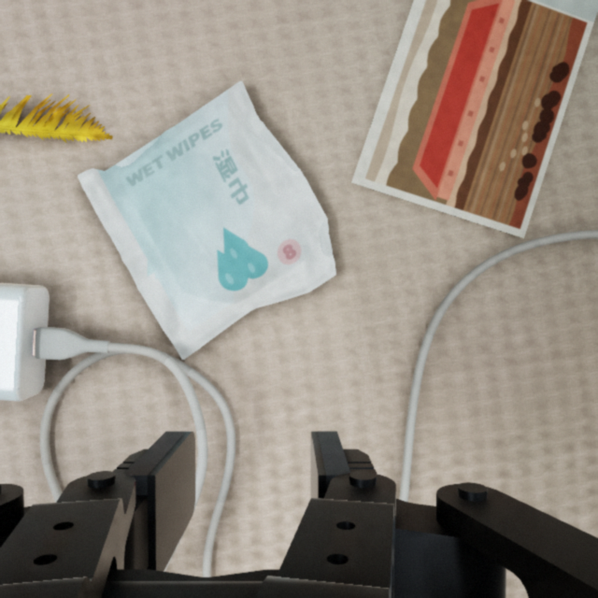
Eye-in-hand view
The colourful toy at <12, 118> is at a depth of 0.26 m.
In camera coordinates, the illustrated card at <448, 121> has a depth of 0.26 m.
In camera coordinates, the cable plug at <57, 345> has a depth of 0.25 m.
